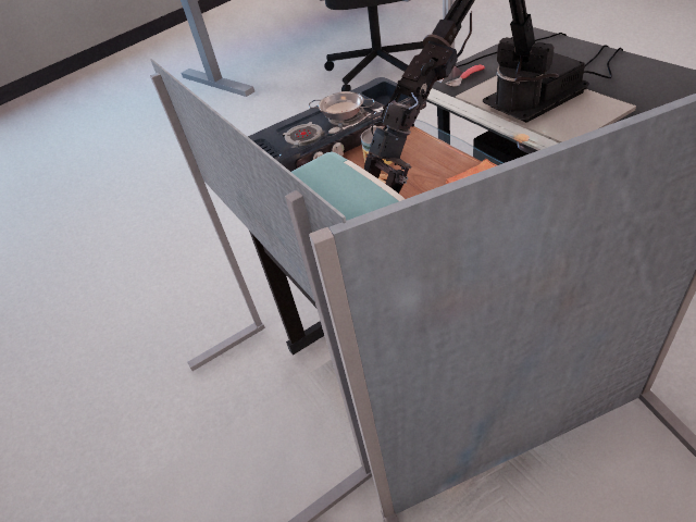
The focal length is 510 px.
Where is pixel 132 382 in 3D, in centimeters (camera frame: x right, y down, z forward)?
(-67.2, 37.8, 160.3)

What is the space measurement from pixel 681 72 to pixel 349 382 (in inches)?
40.30

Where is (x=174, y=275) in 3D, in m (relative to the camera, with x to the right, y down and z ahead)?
(-0.654, 0.055, 1.939)

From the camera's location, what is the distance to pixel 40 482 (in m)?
1.400

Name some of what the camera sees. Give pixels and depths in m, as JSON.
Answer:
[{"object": "pot", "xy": [332, 106], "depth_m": 1.145}]

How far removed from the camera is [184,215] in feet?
7.264

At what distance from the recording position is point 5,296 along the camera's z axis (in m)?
1.998

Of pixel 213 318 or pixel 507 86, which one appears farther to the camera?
pixel 213 318

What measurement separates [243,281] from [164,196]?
40.80 inches

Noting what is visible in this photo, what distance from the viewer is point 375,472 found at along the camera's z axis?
1.026m

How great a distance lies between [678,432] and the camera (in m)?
1.227

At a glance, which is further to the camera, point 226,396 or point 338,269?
point 226,396

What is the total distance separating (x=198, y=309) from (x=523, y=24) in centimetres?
133.6

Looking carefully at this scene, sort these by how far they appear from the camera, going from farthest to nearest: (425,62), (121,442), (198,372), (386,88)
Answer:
1. (198,372)
2. (121,442)
3. (386,88)
4. (425,62)

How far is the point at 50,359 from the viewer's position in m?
1.723

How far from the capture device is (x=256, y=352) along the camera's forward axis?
1.615 m

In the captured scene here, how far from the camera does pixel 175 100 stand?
3.623 feet

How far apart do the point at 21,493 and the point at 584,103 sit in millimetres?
1709
